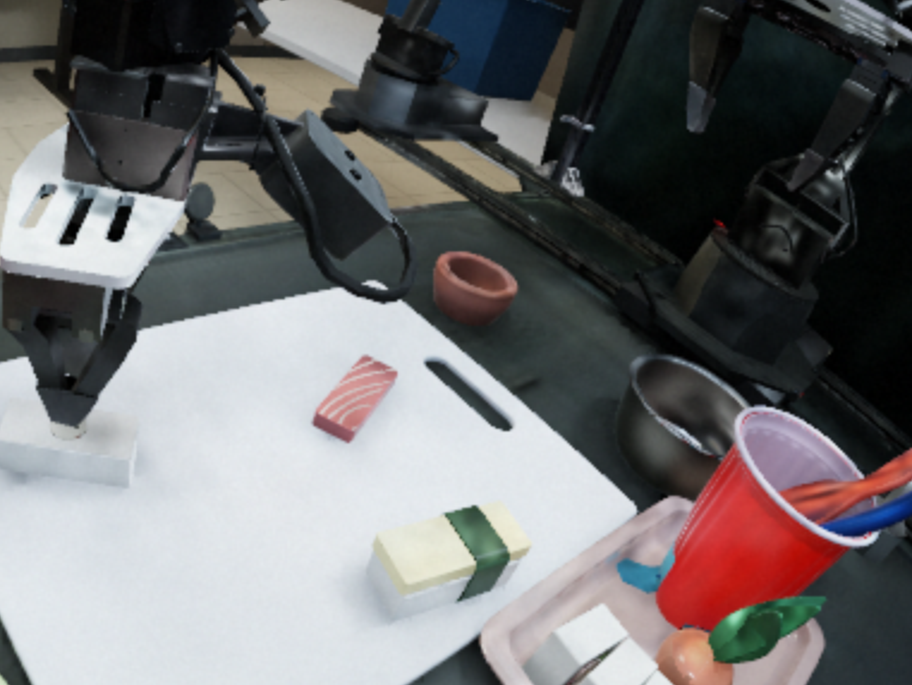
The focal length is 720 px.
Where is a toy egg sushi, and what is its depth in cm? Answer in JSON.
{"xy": [410, 573], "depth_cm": 31.2}
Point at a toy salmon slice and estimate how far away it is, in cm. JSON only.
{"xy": [353, 393], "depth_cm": 43.4}
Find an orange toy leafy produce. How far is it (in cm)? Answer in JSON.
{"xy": [764, 621], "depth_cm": 28.3}
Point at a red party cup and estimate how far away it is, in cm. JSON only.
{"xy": [762, 542], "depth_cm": 30.8}
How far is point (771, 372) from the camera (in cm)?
59.5
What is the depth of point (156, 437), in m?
0.379
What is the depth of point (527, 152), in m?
1.187
